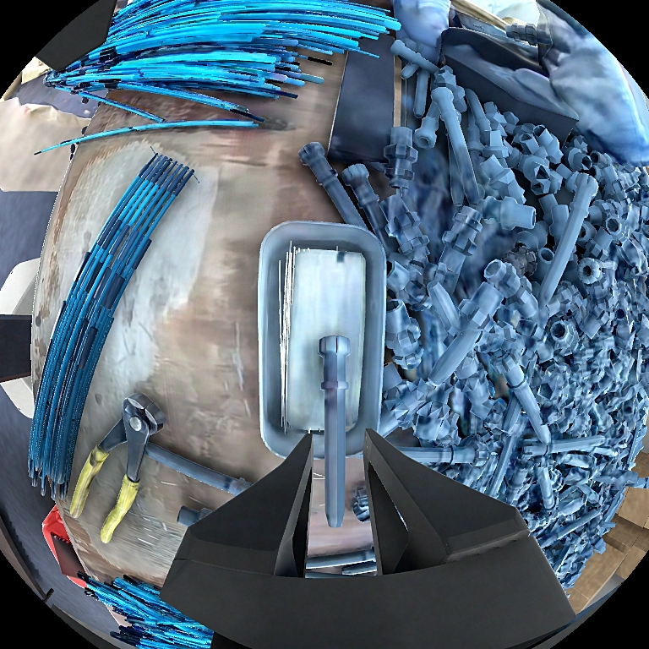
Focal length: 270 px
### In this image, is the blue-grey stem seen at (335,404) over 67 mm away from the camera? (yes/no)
Yes.

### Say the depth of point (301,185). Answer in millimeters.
165 mm.

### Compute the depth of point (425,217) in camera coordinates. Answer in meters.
0.176 m.

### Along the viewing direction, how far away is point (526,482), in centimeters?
15.3 cm.

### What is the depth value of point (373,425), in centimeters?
13.6 cm.

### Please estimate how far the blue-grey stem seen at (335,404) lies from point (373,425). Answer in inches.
1.0 in.

